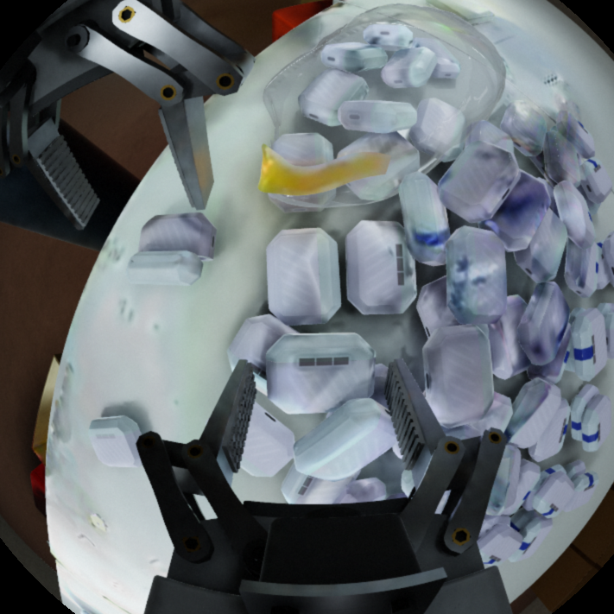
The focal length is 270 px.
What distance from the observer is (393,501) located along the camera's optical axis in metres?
0.07

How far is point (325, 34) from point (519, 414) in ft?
1.29

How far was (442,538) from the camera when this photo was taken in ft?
0.16

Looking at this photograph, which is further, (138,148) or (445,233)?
(138,148)

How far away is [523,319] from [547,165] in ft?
0.48

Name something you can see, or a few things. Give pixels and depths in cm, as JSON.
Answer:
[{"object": "white case", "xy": [314, 368], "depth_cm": 13.2}]

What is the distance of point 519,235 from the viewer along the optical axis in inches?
4.93

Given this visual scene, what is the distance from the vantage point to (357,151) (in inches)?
6.02

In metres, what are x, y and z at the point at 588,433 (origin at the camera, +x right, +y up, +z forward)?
(0.259, -0.119, 0.130)

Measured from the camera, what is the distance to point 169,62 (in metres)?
0.07

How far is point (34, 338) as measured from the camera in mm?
952

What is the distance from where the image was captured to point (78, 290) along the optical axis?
946mm

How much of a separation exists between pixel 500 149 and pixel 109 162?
1.499 feet

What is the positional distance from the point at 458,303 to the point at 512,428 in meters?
0.12

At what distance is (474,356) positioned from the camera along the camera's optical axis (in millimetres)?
129

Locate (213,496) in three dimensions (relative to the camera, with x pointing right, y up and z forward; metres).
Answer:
(-0.029, -0.058, 0.064)

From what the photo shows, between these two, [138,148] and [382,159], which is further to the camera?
[138,148]

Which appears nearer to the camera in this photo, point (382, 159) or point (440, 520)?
point (440, 520)
